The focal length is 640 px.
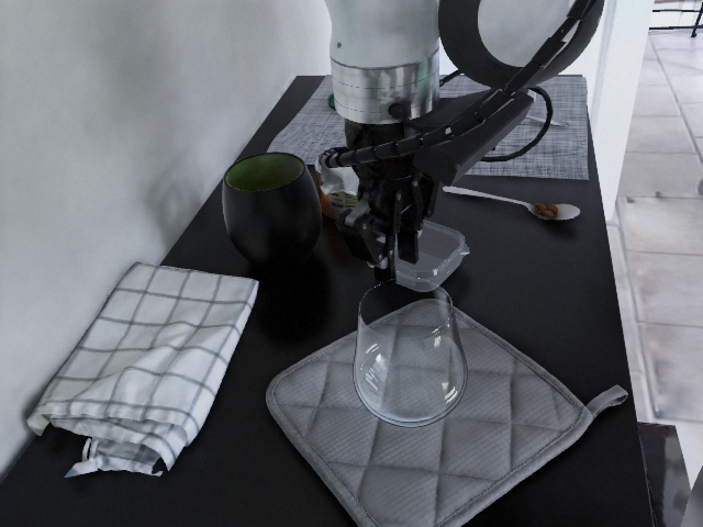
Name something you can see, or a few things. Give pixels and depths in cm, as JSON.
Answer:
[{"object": "silver spoon", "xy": [571, 213], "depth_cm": 73.6}, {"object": "clear stemless glass", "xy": [419, 333], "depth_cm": 54.6}, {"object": "white checked towel", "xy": [126, 362], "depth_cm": 58.6}, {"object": "black mug", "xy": [257, 201], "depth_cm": 64.5}]

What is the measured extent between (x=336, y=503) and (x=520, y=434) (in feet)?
0.50

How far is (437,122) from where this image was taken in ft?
1.64

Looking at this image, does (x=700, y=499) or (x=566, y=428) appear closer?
(x=566, y=428)

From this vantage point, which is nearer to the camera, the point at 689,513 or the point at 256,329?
the point at 256,329

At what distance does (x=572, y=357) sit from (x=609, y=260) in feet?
0.50

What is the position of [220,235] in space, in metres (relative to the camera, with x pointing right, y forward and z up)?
(-0.160, 0.784, 0.034)

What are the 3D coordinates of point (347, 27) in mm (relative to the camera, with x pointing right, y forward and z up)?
(-3, 478, 175)

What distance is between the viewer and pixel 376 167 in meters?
0.54

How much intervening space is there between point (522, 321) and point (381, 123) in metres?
0.24

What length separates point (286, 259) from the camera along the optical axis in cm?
68.9

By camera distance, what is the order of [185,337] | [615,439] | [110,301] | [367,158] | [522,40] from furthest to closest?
[110,301]
[185,337]
[615,439]
[367,158]
[522,40]

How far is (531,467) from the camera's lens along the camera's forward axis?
0.48m

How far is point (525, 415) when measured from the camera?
20.37 inches

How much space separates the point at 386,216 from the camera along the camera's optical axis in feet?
1.92

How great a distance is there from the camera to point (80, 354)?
0.61 metres

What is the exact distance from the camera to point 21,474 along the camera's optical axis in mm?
529

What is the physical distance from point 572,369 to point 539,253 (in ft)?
0.56
